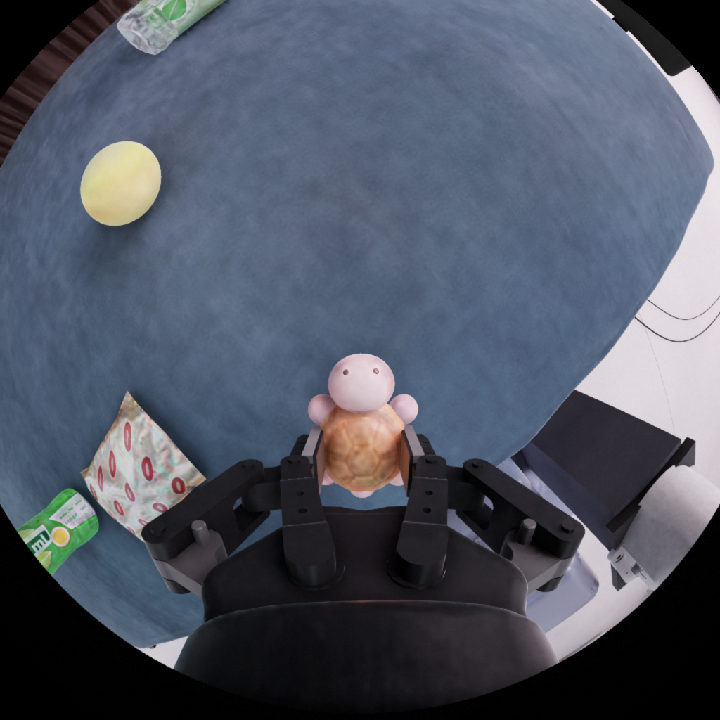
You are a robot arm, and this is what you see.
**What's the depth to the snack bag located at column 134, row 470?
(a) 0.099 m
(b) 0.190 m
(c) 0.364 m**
(b)

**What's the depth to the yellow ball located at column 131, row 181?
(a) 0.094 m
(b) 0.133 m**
(b)

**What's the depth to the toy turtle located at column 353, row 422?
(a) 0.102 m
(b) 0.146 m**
(b)

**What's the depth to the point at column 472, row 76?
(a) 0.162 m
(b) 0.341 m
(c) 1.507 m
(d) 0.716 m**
(a)

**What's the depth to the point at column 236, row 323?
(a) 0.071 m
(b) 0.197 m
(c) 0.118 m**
(b)

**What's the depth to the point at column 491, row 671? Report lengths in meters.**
0.020 m.

